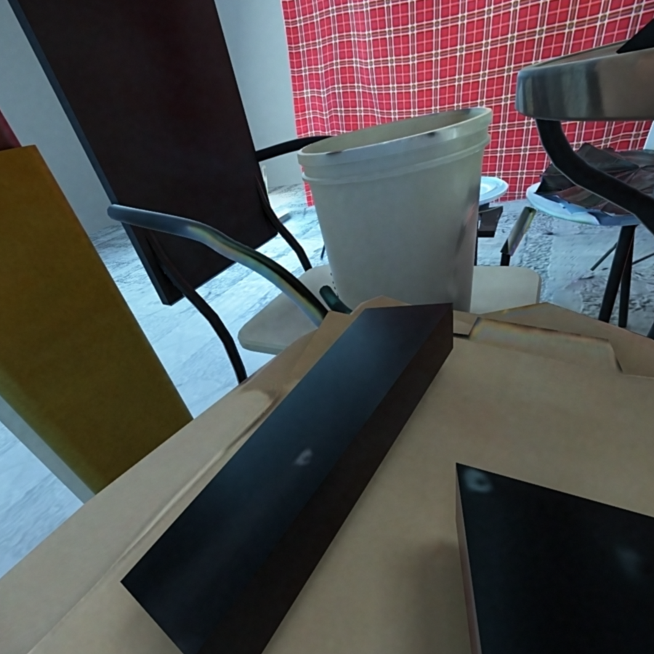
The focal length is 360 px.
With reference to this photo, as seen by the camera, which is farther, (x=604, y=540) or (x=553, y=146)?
(x=553, y=146)

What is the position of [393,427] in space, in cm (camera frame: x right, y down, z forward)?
(3.1, 4.7, 16.5)

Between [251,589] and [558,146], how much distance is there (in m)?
0.497

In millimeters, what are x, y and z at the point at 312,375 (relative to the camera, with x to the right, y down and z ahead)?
(-8, 26, 188)

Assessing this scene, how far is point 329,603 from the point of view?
0.421 ft

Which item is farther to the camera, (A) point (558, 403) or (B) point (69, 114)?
(B) point (69, 114)

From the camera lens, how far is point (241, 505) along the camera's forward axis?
0.125m

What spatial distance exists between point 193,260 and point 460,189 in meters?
0.511

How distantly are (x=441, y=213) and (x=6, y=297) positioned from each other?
447mm

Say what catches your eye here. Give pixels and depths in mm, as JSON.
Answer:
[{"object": "black rectangular block", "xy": [257, 515], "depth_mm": 117}, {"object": "armchair", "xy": [105, 36], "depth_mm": 547}, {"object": "white bucket", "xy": [419, 218], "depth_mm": 405}]

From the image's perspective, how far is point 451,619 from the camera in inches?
4.70

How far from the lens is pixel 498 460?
171 mm

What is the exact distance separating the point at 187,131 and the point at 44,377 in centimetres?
51.6

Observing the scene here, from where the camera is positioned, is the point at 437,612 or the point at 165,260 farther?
the point at 165,260

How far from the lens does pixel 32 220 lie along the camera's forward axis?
35.3cm

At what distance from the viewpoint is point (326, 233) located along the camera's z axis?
47.0 cm

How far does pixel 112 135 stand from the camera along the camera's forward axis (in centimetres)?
56.3

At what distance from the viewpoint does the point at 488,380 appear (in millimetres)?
217
